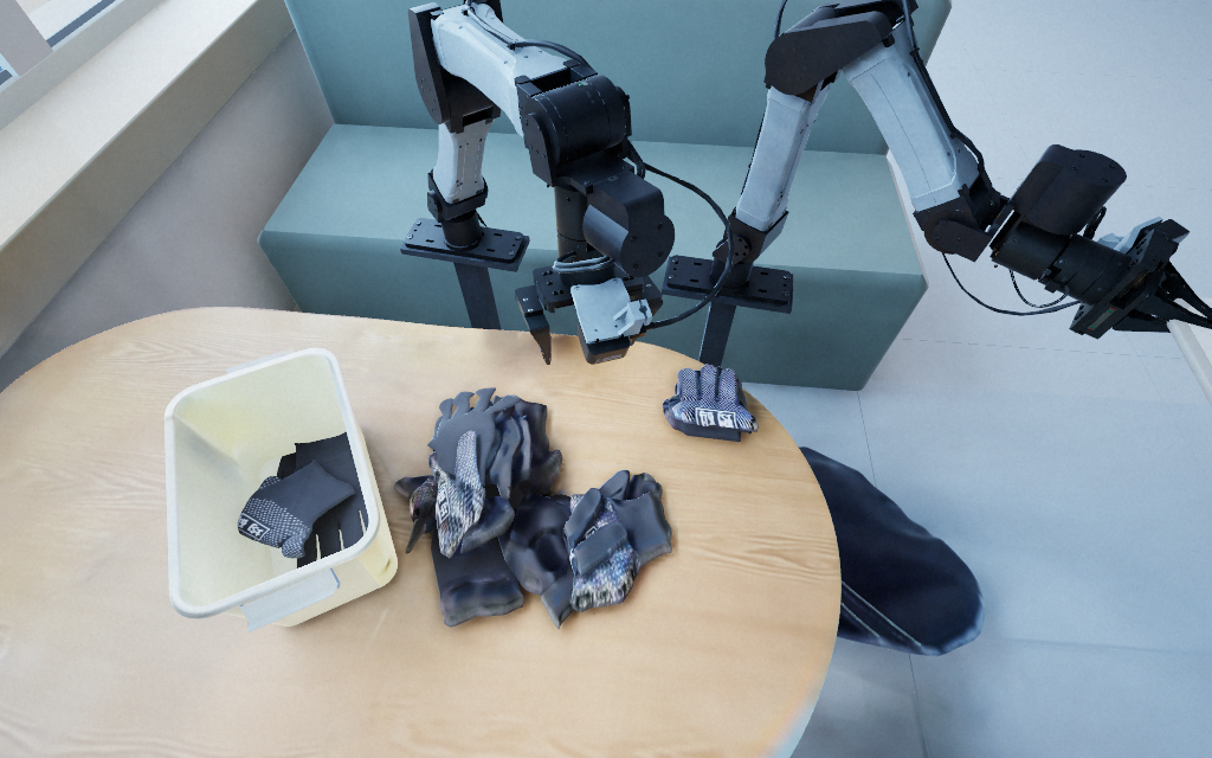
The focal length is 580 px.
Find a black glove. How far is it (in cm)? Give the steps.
Pixel: (540, 524)
Endpoints: (531, 592), (536, 493)
Span in the image = √((536 - 531)² + (592 - 493)²) = 99 px
Actual span ≈ 11.7 cm
Distance = focal length · actual span / span in the image = 580 · 11.7 / 99 = 68.5 cm
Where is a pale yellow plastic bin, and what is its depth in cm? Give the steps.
Pixel: (219, 477)
Endpoints: (227, 374), (295, 623)
Span in the image = √((295 - 227)² + (623 - 374)²) = 258 px
Actual span ≈ 29.0 cm
Distance = focal length · actual span / span in the image = 580 · 29.0 / 258 = 65.2 cm
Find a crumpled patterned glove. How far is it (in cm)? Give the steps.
Pixel: (605, 566)
Endpoints: (569, 551), (671, 541)
Span in the image = √((671 - 569)² + (551 - 541)²) = 102 px
Actual span ≈ 12.2 cm
Distance = focal length · actual span / span in the image = 580 · 12.2 / 102 = 69.4 cm
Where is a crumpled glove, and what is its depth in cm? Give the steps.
Pixel: (452, 519)
Endpoints: (436, 497), (485, 490)
Span in the image = √((485 - 436)² + (497 - 490)²) = 49 px
Actual span ≈ 5.7 cm
Distance = focal length · actual span / span in the image = 580 · 5.7 / 49 = 67.5 cm
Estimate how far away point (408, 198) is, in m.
1.359
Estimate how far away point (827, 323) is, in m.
1.325
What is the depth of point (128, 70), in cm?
117.6
